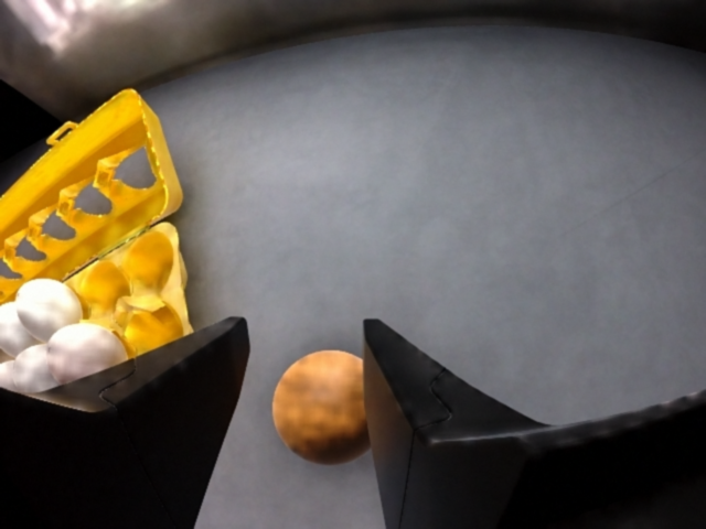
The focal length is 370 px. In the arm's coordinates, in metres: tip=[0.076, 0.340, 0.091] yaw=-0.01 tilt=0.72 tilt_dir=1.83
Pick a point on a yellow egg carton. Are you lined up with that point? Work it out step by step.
Yellow egg carton: at (156, 269)
Going straight down, the gripper lands at: (338, 355)
Offset right in the image ≈ -0.130 m
Offset up in the image ≈ 0.057 m
Image right, in the arm's axes = (cos(yaw), sin(yaw)) = (cos(-0.01), sin(-0.01)) = (1.000, -0.010)
Image up, in the arm's axes = (-sin(yaw), cos(yaw)) = (0.010, 1.000)
Move = offset right × image right + offset up × image up = -0.130 × (1.000, -0.010) + 0.057 × (0.010, 1.000) = (-0.129, 0.058) m
Target = tip + move = (0.076, 0.340) + (-0.129, 0.058) = (-0.053, 0.398) m
Length of the move = √((-0.129)² + 0.058²) = 0.141 m
Lined up (within 0.02 m)? 0.141 ≥ 0.02, so no
